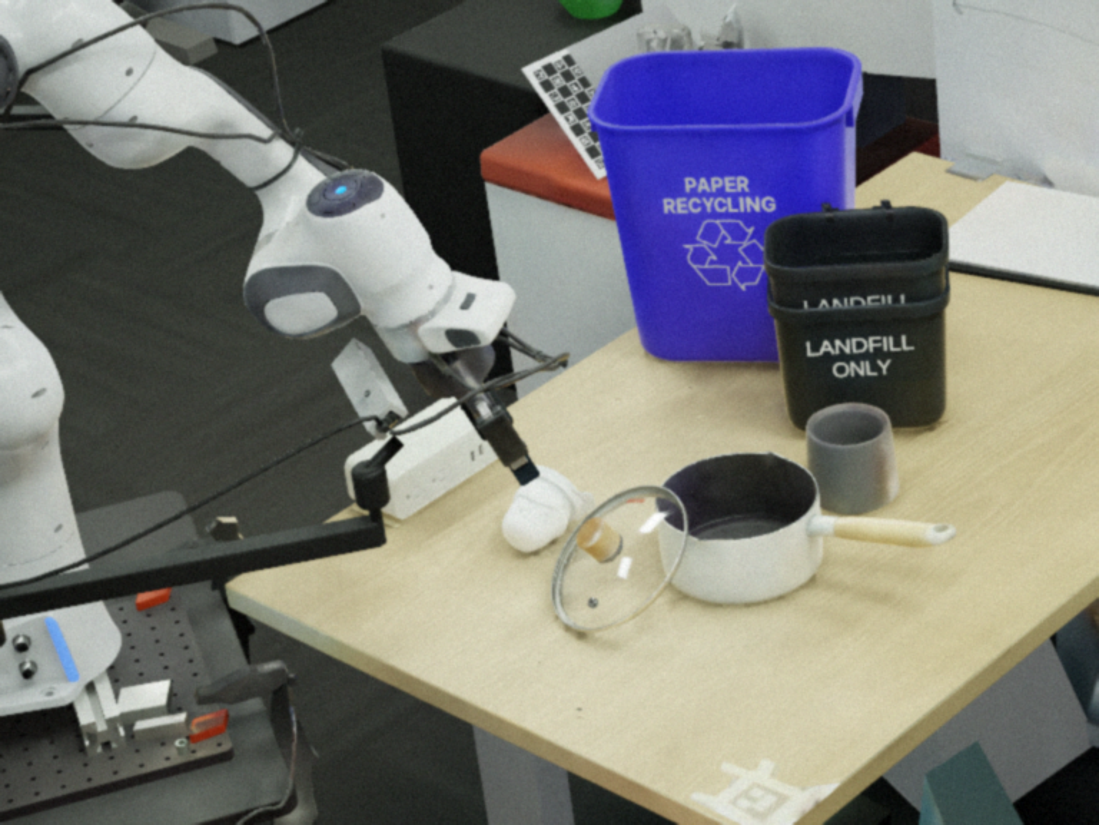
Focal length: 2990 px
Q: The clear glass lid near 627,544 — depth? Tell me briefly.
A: I'd say 2.93 m.
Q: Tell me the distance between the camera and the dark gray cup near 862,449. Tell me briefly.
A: Around 3.03 m.
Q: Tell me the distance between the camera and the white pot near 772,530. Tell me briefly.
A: I'd say 3.05 m.
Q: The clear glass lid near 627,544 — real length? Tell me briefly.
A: 0.17 m end to end.
